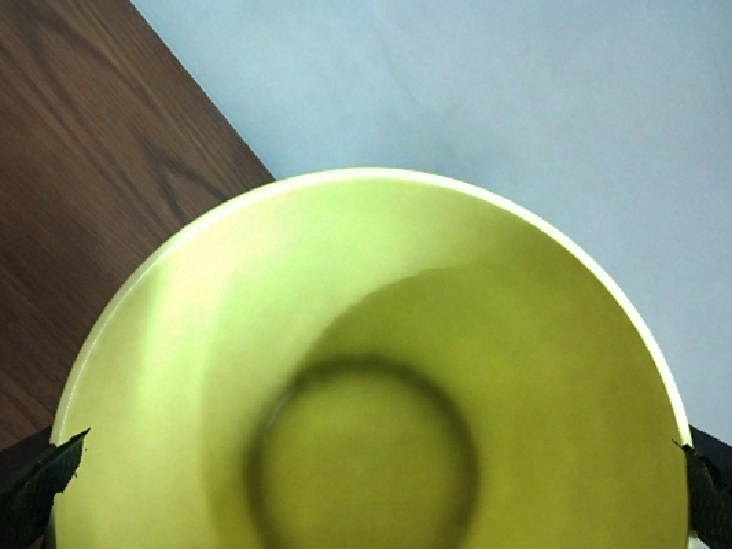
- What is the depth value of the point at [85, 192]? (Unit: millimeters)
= 392
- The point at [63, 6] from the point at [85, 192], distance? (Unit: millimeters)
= 133
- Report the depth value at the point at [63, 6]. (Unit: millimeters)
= 431
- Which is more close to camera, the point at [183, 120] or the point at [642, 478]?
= point at [642, 478]
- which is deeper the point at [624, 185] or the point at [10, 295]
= point at [624, 185]
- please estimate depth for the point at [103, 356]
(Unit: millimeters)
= 86
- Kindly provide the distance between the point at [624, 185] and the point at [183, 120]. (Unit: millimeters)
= 351
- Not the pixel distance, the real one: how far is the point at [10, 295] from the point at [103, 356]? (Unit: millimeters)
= 276
